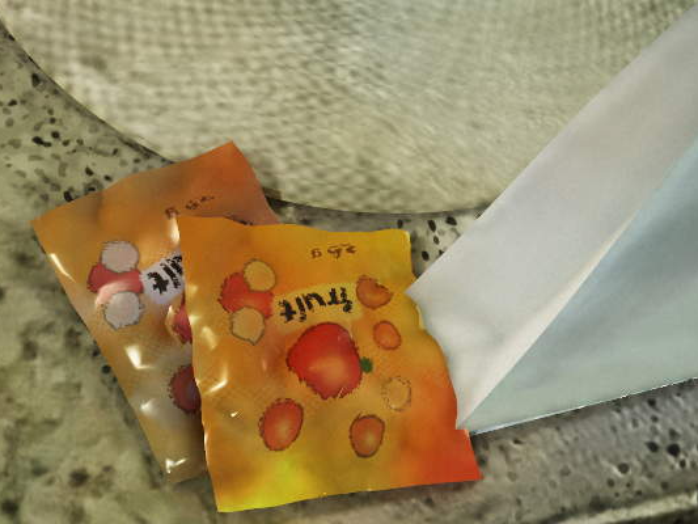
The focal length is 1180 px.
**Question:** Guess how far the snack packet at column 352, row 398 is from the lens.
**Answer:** approximately 428 mm

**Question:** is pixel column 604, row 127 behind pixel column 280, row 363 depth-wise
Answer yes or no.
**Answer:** no

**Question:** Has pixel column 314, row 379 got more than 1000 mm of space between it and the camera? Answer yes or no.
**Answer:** no

